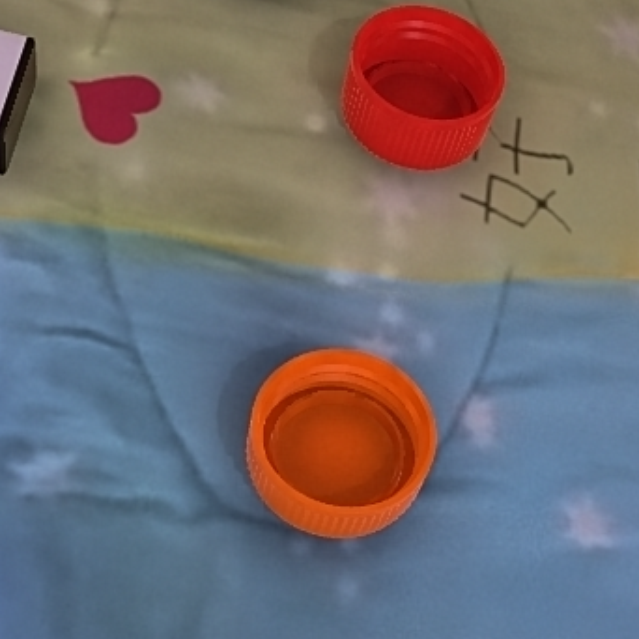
the red bottle cap seen at (447,92) or the orange bottle cap seen at (344,411) farther away = The red bottle cap.
the orange bottle cap seen at (344,411) to the red bottle cap seen at (447,92) straight line = 0.079 m.
pixel (397,73) ↔ pixel (440,60) distance = 0.009 m.
sensor-to-pixel (410,165) distance = 0.288 m.
pixel (397,73) distance to camera = 0.301 m.
depth to pixel (440,60) = 0.302 m.
